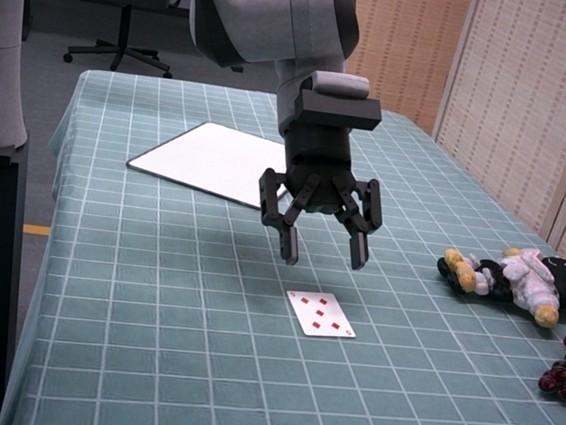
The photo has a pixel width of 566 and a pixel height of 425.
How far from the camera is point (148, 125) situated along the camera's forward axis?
1261 mm

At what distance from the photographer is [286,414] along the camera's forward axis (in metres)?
0.64

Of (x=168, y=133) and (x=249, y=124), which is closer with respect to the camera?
(x=168, y=133)

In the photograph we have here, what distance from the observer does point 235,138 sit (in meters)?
1.28

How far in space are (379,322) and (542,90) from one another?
0.63 meters

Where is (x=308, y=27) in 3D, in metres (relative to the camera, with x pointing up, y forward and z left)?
(0.194, 0.767, -0.026)

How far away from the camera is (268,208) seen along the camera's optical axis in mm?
775

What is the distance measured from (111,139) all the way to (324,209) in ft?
1.60

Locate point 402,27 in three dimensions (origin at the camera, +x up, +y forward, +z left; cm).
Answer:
(47.6, 188.6, -30.9)

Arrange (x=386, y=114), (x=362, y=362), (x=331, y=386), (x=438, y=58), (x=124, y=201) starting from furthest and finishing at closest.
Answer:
1. (x=438, y=58)
2. (x=386, y=114)
3. (x=124, y=201)
4. (x=362, y=362)
5. (x=331, y=386)

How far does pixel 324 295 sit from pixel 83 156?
0.45 metres

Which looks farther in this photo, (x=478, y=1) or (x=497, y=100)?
(x=478, y=1)

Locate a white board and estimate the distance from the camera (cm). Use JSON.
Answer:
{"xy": [236, 167], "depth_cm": 114.6}

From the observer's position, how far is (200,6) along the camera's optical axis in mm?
763

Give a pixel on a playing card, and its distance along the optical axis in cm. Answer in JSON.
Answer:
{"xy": [326, 320], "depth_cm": 78.7}

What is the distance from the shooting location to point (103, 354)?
0.66 meters

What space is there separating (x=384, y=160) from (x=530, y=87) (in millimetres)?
282

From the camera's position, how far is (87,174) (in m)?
1.02

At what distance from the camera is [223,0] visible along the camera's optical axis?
758mm
